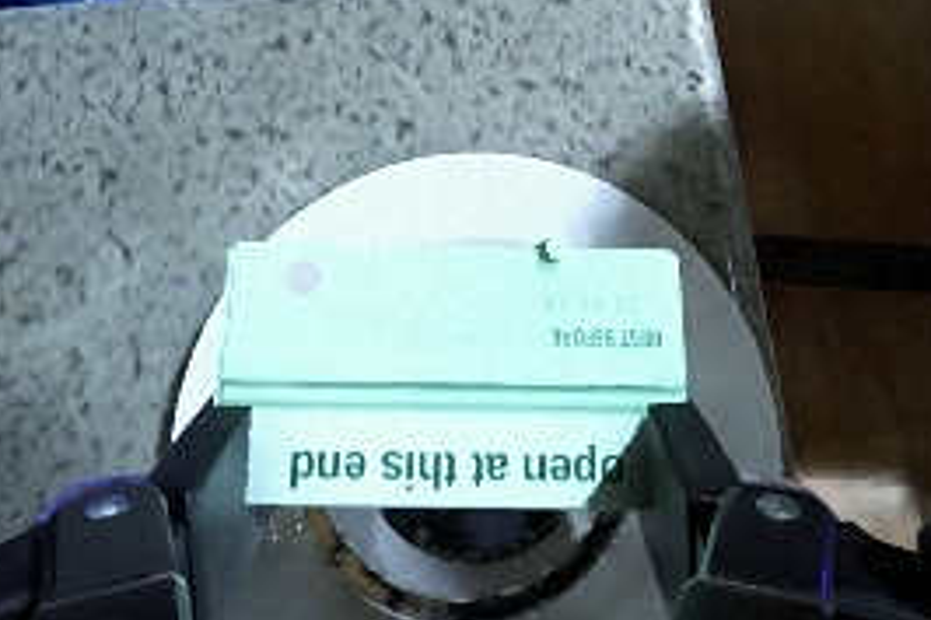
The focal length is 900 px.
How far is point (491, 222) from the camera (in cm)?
35.8
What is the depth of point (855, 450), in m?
1.16
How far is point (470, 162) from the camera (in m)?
0.36
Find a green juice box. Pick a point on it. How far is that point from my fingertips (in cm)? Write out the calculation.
Where the fingertips would meet: at (454, 429), depth ≈ 14.4 cm
Green juice box: at (477, 404), depth ≈ 12.6 cm
Forward = object depth − fingertip depth = 12.6 − 14.4 = -1.8 cm
Right of the fingertips ≈ 0.4 cm
Down from the fingertips ≈ -0.8 cm
Distance = √(forward² + right² + down²) = √((-1.8)² + 0.4² + (-0.8)²) = 2.0 cm
